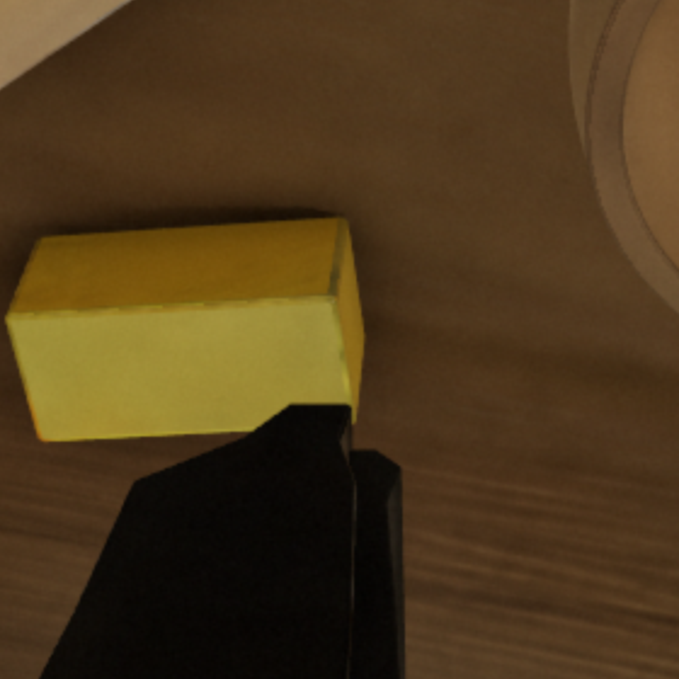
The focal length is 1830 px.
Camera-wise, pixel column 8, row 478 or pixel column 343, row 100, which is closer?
Pixel column 343, row 100, it seems.
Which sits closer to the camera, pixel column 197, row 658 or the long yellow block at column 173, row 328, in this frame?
Pixel column 197, row 658, it seems.
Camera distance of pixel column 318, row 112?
It's 0.335 m away.
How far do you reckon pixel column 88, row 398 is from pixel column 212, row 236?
Approximately 0.038 m.
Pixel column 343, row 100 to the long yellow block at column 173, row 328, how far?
About 0.052 m.
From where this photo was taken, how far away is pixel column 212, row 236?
About 0.347 m from the camera.
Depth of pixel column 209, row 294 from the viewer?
About 0.330 m.
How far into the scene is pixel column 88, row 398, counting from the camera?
The camera is 0.343 m from pixel column 88, row 398.
